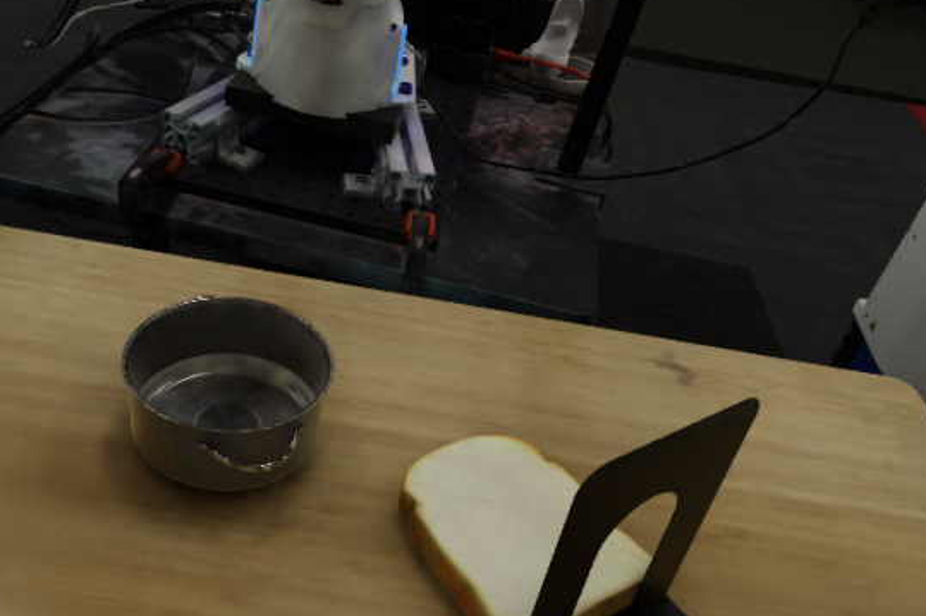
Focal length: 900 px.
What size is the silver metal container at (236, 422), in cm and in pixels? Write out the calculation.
Actual size ≈ 10.7 cm
Opposite edges: (129, 392), (325, 392)
Size in the image = 325 - 129 = 196 px
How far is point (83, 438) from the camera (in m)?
0.54
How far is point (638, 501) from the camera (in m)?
0.41
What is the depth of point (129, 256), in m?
0.68
